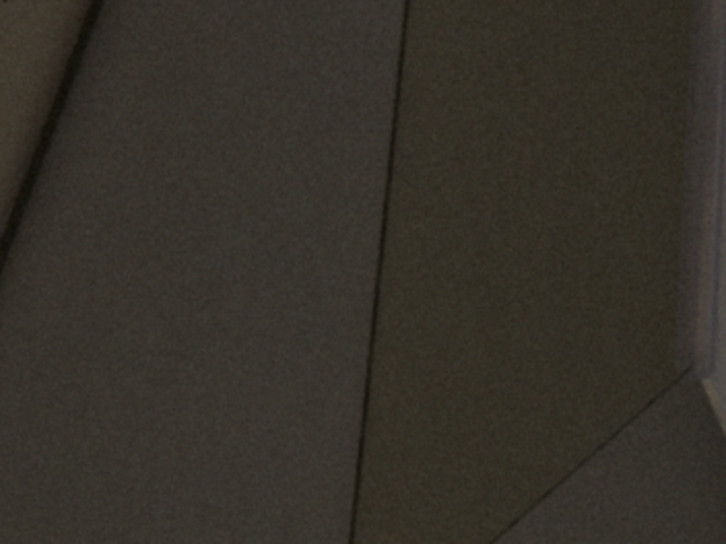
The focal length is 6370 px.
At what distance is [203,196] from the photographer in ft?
1.861

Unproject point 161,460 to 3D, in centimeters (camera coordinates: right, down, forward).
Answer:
(-1.7, 1.6, 54.1)

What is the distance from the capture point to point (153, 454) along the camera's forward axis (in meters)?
0.542

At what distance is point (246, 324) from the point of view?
1.821 ft

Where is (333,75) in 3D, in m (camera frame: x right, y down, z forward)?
(-0.003, -0.018, 0.581)

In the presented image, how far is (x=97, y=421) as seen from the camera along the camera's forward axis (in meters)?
0.544

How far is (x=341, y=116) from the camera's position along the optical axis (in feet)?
1.893

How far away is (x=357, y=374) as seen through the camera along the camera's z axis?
0.551 meters

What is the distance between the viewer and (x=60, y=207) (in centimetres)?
56.5

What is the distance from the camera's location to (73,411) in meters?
0.545

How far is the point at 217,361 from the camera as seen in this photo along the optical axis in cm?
55.1
